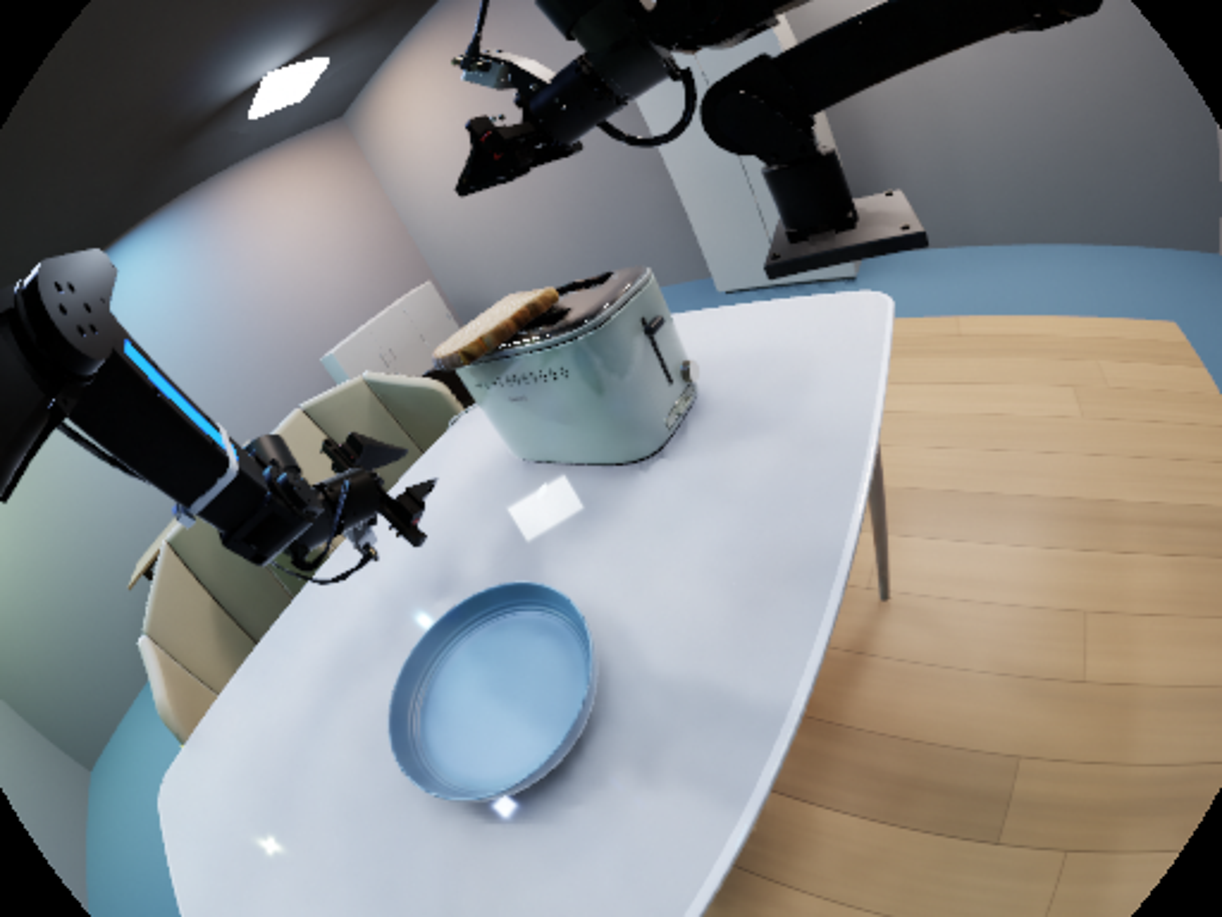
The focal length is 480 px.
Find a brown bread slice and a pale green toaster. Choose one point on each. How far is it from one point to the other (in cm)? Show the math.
Brown bread slice: at (461, 354), depth ≈ 48.9 cm
Pale green toaster: at (545, 409), depth ≈ 54.3 cm
Gap in the image plane ≈ 10.2 cm
Depth gap = 54.3 − 48.9 = 5.4 cm
Distance = √(gap in the image plane² + depth gap²) = √(10.2² + 5.4²) = 11.5 cm
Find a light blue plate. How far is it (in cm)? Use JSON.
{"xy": [507, 688], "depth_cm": 37.0}
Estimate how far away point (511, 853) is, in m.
0.252
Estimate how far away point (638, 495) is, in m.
0.508
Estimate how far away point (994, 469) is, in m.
1.081
